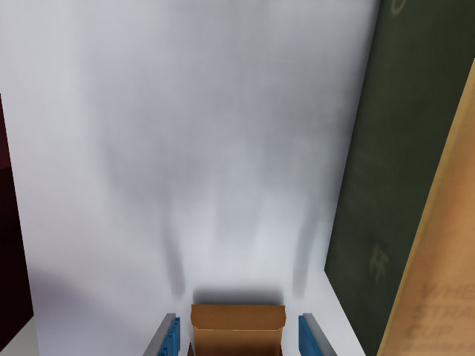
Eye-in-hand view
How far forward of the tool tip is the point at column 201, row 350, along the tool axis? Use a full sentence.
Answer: Ignoring sideways offset, the point at column 201, row 350 is ahead of the fingertips along the gripper's axis by 3.5 cm.
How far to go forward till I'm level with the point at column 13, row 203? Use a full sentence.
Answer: The remaining forward travel before the fingers are even with the point at column 13, row 203 is 12.9 cm.
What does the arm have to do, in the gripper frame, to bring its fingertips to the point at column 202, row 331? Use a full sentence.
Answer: The fingertips will meet the point at column 202, row 331 after a gripper-frame move of 2.7 cm to the left, 1.6 cm down and 2.6 cm forward.
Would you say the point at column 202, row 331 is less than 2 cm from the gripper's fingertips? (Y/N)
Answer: N.
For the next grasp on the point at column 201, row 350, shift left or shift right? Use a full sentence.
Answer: From the hand's current position, the point at column 201, row 350 is to the left.
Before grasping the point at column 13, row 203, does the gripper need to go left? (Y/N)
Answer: Y.
